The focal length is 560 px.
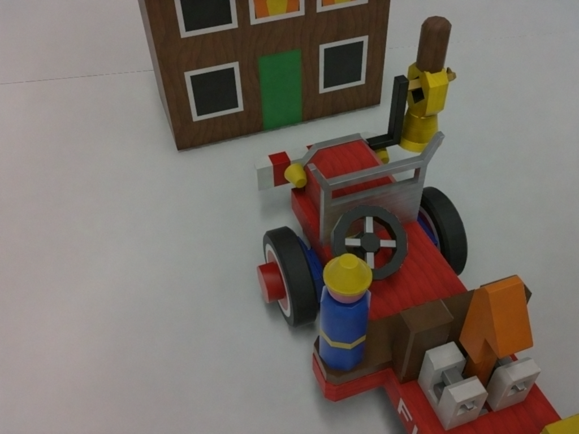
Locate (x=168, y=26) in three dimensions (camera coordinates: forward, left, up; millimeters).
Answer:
(315, 69, 108)

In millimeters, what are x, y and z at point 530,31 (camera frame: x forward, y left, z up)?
(481, -209, 161)

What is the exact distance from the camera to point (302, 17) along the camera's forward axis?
1.111 feet

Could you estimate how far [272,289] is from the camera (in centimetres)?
25.5

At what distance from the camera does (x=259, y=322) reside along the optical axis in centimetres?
27.8

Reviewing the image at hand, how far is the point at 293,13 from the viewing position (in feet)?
1.098

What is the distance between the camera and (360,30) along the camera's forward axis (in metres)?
0.358

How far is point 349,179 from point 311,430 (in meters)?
0.108

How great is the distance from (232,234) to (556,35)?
0.343 m

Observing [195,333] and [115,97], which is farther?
[115,97]

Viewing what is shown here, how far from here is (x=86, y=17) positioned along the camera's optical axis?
1.714 ft

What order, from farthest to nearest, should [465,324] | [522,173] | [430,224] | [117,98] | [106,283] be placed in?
[117,98]
[522,173]
[106,283]
[430,224]
[465,324]

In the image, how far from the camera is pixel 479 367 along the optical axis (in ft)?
0.605

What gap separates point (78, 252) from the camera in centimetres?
31.5

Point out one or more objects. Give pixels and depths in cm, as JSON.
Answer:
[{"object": "toy truck wheel", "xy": [297, 266], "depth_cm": 24.4}, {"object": "orange toy block", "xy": [490, 323], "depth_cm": 16.4}, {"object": "steering wheel", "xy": [359, 243], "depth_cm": 21.9}, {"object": "firefighter", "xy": [334, 337], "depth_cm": 18.8}]

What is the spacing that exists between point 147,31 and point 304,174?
15.7 cm

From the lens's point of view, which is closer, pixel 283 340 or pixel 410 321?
pixel 410 321

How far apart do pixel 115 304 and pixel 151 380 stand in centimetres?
5.1
